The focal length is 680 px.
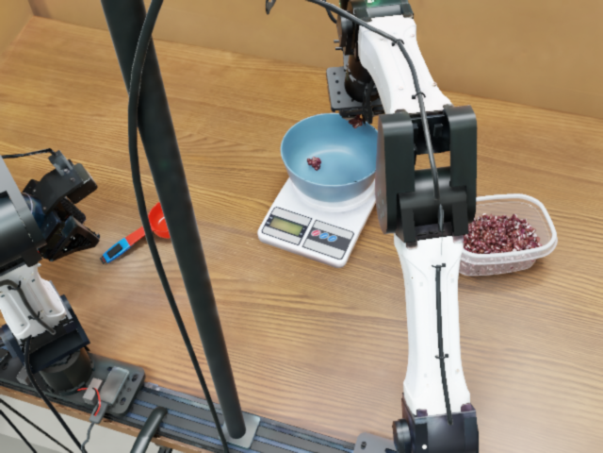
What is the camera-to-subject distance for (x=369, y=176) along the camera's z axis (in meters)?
1.059

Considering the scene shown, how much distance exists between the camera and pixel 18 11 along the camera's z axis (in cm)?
148.7

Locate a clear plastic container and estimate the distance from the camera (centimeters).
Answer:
[491,262], 99.5 centimeters

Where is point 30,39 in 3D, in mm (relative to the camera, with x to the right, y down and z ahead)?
(-590, -407, 1485)

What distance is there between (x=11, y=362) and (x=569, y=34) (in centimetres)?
103.3

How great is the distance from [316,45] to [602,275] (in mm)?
688

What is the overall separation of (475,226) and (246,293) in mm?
368

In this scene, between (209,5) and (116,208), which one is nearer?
(116,208)

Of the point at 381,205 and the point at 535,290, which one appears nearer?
the point at 381,205

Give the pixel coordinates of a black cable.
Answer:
[134, 85]

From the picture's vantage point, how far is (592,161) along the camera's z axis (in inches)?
47.58

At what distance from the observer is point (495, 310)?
3.338ft

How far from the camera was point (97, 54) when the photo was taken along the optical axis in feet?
4.741

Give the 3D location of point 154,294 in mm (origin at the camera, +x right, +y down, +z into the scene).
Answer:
(-227, 105, 1050)

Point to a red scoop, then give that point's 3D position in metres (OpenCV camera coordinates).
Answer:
(112, 253), at (-0.301, 0.043, 1.086)

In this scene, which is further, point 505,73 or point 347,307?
point 505,73

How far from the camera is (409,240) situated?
677mm

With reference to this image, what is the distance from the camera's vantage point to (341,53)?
1356 millimetres

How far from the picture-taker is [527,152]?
1227mm

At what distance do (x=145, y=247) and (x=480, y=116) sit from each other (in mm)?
666
